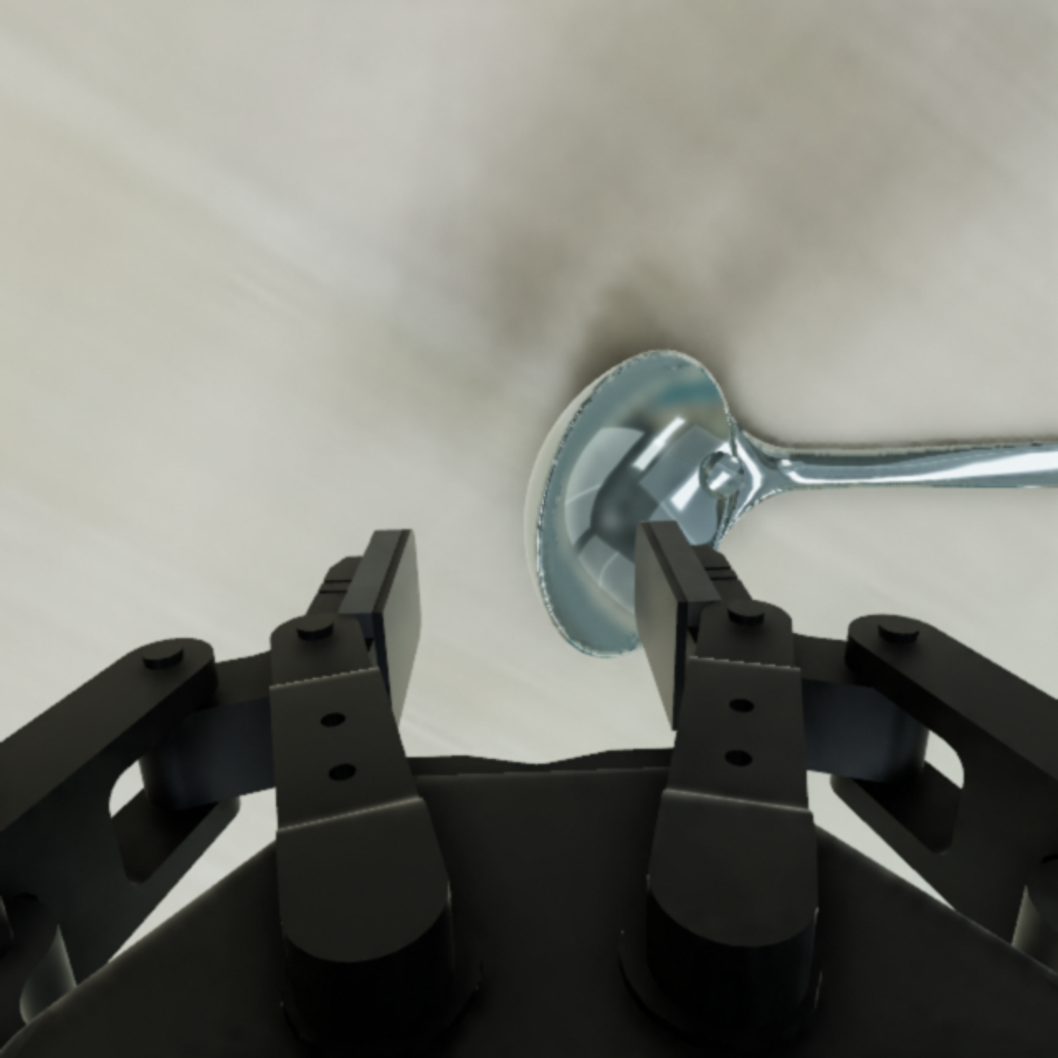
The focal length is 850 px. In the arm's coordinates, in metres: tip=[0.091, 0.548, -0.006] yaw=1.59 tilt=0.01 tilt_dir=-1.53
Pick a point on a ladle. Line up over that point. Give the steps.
Ladle: pixel (630, 422)
Going straight down, the gripper lands at: (525, 530)
Error right in the picture ≈ 0.027 m
Error up in the picture ≈ 0.013 m
Picture right, in the arm's axes = (cos(yaw), sin(yaw)) = (cos(1.59), sin(1.59)) = (-0.019, 1.000)
Picture up, in the arm's axes = (-sin(yaw), cos(yaw)) = (-1.000, -0.019)
Move = error right × picture right + error up × picture up = 0.027 × (-0.019, 1.000) + 0.013 × (-1.000, -0.019) = (-0.014, 0.027) m
Goal = tip + move = (0.091, 0.548) + (-0.014, 0.027) = (0.077, 0.575) m
Length of the move = √((-0.014)² + 0.027²) = 0.030 m
Lined up already (within 0.02 m)? 0.030 ≥ 0.02, so no
